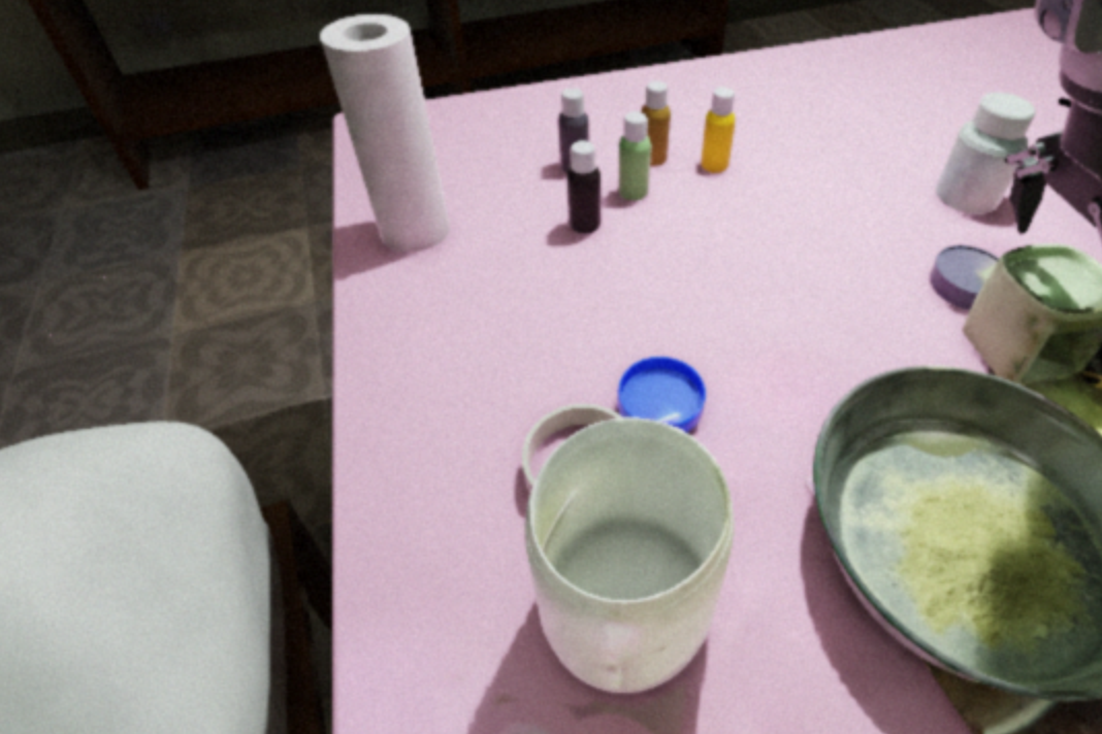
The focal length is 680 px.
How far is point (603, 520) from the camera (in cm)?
46.2
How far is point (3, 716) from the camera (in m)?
0.388
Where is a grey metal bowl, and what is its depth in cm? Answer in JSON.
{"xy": [944, 497], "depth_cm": 48.6}
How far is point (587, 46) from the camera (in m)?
2.215
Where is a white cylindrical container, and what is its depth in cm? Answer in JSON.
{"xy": [611, 563], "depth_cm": 44.9}
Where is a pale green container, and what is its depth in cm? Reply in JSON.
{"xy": [1034, 314], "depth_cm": 52.2}
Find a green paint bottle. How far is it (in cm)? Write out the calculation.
Pixel: (628, 190)
Endpoints: (632, 199), (637, 111)
Apparent span = √((637 − 632)² + (199 − 111)²) = 88 px
Real span ≈ 9.5 cm
Depth = focal length × real span / apparent span = 680 × 9.5 / 88 = 73.4 cm
